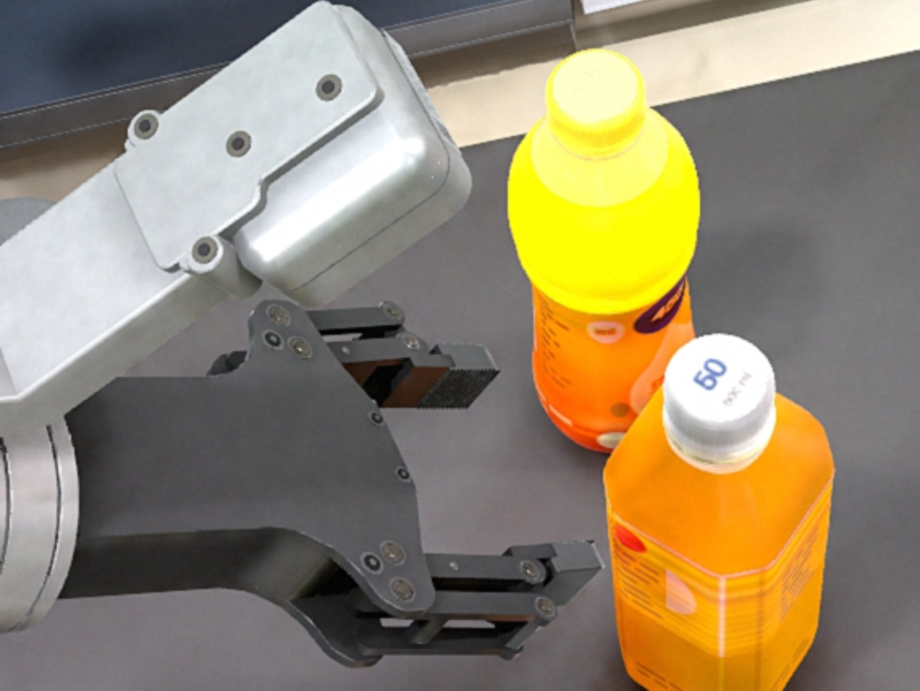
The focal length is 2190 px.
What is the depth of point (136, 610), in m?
0.84
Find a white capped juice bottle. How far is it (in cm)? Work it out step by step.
Position in the image: (751, 622)
Edge pixels: (609, 538), (827, 538)
Size in pixels = 827 - 609 = 218 px
Physical size ≈ 7.3 cm
Distance = focal length · physical size / size in pixels = 2190 · 7.3 / 218 = 73.3 cm
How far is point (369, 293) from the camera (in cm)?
90.2
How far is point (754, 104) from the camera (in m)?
0.94
